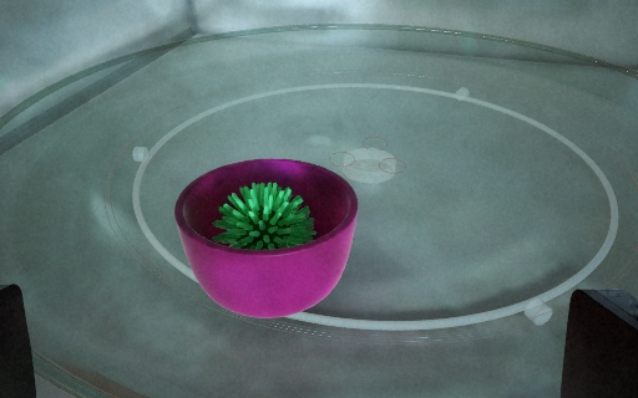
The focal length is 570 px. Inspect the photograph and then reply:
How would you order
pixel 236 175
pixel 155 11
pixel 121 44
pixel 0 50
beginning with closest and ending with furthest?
pixel 236 175 → pixel 0 50 → pixel 121 44 → pixel 155 11

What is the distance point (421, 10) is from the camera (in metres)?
0.452

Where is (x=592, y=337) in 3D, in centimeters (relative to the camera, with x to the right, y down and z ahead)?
(3.8, 1.9, 7.8)

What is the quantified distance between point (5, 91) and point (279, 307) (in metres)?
0.231

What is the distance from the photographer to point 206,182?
20.2 cm

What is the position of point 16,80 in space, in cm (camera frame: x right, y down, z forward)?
(-17.1, -6.7, 32.1)

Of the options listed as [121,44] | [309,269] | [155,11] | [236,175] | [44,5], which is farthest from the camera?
[155,11]

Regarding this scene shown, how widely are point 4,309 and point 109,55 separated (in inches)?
13.98

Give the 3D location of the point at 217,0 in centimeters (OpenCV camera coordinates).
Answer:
(-8.8, -17.2, 49.2)

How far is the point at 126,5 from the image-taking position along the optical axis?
16.86 inches

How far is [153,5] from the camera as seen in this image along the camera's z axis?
0.453m

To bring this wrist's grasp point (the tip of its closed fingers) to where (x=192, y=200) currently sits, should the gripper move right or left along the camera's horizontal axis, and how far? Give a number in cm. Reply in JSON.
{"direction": "left", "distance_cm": 4.0}

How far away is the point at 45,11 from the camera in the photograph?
0.357m

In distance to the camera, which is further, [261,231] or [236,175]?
[236,175]

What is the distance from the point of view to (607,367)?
0.245 feet

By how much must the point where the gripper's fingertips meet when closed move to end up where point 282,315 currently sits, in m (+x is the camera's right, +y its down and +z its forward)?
(-0.008, 0.018, 0.082)

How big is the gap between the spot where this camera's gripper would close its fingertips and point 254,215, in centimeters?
8.3

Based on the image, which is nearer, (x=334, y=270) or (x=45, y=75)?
(x=334, y=270)

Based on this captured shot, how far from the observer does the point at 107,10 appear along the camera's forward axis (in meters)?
0.410

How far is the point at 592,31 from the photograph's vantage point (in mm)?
428

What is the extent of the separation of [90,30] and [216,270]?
28.2 cm

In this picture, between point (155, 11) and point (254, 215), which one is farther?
point (155, 11)

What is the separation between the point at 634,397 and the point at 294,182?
0.509 ft

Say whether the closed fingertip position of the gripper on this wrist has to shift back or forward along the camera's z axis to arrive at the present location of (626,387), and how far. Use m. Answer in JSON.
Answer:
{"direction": "back", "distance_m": 0.030}

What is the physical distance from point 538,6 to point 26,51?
35.7 centimetres

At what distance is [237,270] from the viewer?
0.167 meters

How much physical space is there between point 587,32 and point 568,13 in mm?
21
